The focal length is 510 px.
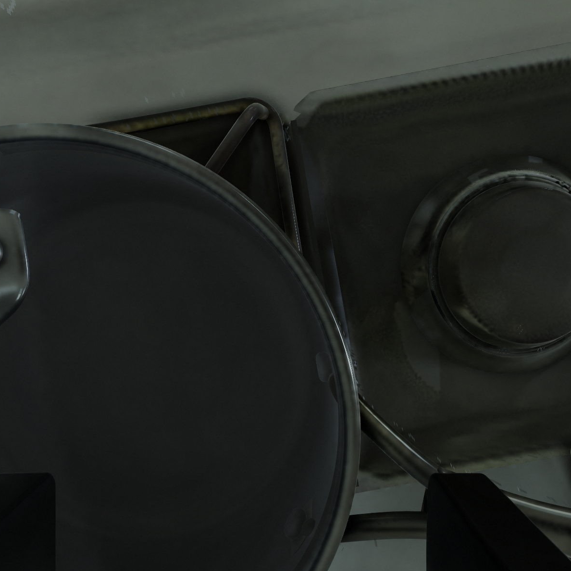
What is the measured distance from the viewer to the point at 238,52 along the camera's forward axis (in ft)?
0.875

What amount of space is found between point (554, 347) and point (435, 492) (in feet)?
0.836

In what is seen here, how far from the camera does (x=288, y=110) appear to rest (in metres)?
0.273

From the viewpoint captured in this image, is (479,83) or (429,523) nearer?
(429,523)

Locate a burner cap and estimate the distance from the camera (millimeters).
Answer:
[523,257], 260 millimeters

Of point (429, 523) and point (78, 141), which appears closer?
point (429, 523)

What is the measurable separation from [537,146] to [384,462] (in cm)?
19.7

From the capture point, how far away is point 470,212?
266mm

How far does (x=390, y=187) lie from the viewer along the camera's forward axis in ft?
0.946

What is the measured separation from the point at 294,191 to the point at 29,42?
15.3 cm

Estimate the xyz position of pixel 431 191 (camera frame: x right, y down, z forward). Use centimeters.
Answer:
(8.2, -5.3, 28.8)

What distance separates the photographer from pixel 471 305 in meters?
0.263

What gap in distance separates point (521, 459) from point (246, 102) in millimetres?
244

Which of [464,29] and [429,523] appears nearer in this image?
[429,523]

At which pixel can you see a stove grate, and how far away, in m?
[254, 106], 0.235 m

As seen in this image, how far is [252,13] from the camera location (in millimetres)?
261

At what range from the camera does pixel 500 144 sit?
0.941ft

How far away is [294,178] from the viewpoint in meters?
0.276

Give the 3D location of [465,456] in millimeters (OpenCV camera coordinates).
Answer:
(100, 96, 287)
